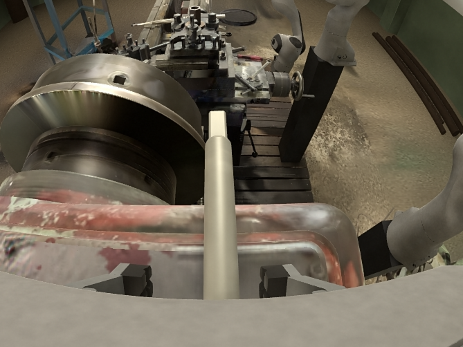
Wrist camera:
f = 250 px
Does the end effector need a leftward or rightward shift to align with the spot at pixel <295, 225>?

right

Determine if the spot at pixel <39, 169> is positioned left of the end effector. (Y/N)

Y

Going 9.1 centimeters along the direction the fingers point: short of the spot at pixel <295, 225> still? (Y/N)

N

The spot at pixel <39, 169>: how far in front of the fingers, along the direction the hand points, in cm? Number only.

16.8

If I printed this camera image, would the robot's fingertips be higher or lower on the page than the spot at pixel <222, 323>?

higher

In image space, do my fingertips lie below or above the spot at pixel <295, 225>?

below

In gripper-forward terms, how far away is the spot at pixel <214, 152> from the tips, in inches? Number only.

1.7

